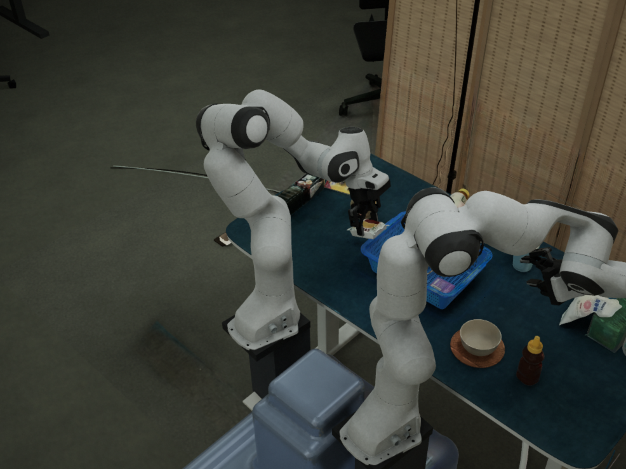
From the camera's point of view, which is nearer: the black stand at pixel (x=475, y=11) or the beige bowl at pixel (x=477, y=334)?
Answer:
beige bowl
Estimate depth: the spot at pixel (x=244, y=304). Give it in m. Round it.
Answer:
2.3
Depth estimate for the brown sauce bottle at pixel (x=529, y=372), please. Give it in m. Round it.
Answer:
2.1
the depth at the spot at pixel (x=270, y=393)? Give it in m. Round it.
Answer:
2.2
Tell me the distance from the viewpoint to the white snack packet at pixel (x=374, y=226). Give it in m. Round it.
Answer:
2.4
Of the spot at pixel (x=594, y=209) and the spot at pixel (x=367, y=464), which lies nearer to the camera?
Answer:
spot at pixel (x=367, y=464)
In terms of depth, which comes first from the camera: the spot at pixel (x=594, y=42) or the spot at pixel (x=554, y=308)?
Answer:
spot at pixel (x=554, y=308)
